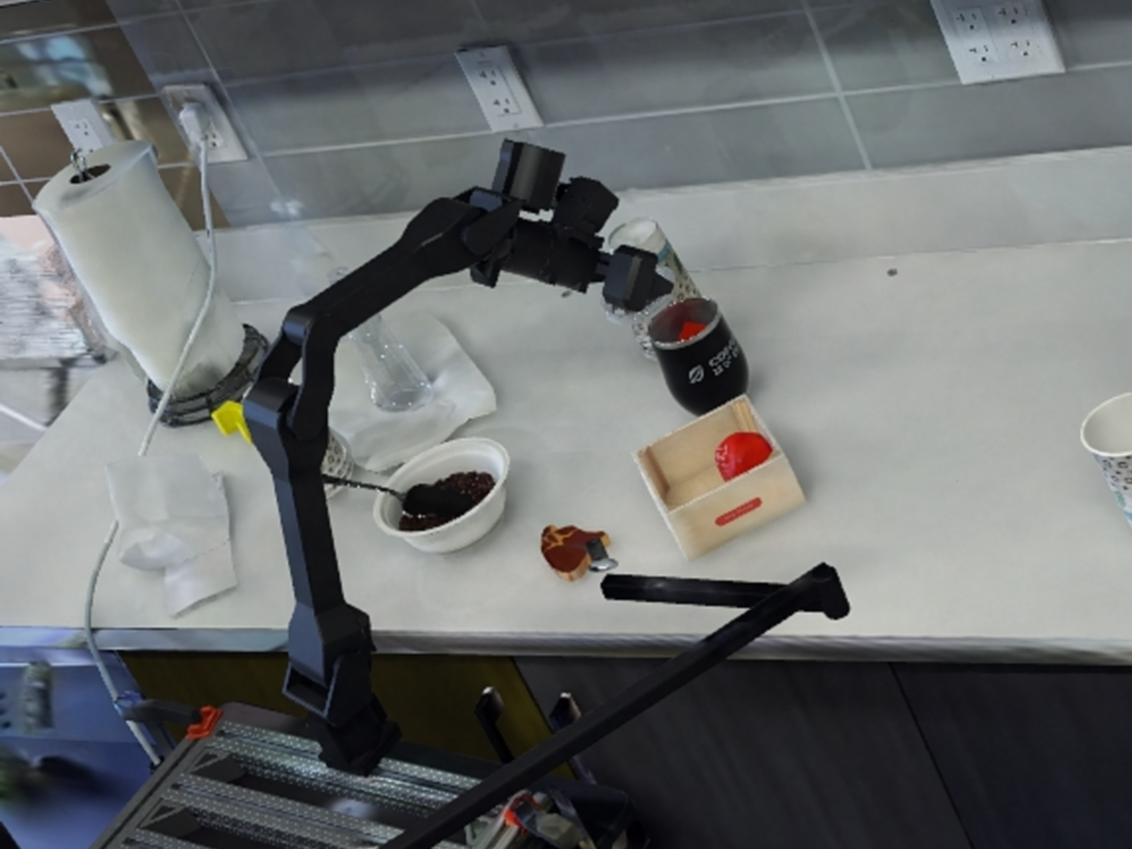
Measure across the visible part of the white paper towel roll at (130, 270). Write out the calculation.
Real size ~ 15.7 cm
Opposite edges: (81, 295), (195, 238)
Size in pixels = sqrt((195 - 81)**2 + (295 - 238)**2) = 127 px
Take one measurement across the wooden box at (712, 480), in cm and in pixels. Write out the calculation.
Real size ~ 13.5 cm
Opposite edges: (657, 509), (780, 446)
Size in pixels = sqrt((780 - 657)**2 + (509 - 446)**2) = 138 px
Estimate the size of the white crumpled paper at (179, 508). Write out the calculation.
Real size ~ 12.5 cm
Opposite edges: (116, 517), (226, 502)
Size in pixels = sqrt((226 - 116)**2 + (517 - 502)**2) = 111 px
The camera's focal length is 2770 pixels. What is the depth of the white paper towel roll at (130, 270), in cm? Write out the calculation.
Depth = focal length * real size / size in pixels = 2770 * 15.7 / 127 = 342.4 cm
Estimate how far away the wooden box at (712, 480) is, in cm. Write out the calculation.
Depth = focal length * real size / size in pixels = 2770 * 13.5 / 138 = 271.0 cm
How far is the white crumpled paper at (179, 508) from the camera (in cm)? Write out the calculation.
Depth = focal length * real size / size in pixels = 2770 * 12.5 / 111 = 311.9 cm
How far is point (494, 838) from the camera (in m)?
2.613
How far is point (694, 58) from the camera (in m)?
3.009
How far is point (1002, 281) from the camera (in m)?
2.936
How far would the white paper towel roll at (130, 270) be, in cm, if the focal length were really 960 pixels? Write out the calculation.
Depth = focal length * real size / size in pixels = 960 * 15.7 / 127 = 118.7 cm
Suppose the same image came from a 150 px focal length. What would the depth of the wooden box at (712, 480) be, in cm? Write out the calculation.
Depth = focal length * real size / size in pixels = 150 * 13.5 / 138 = 14.7 cm
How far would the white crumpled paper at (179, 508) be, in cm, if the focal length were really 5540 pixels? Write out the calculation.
Depth = focal length * real size / size in pixels = 5540 * 12.5 / 111 = 623.9 cm
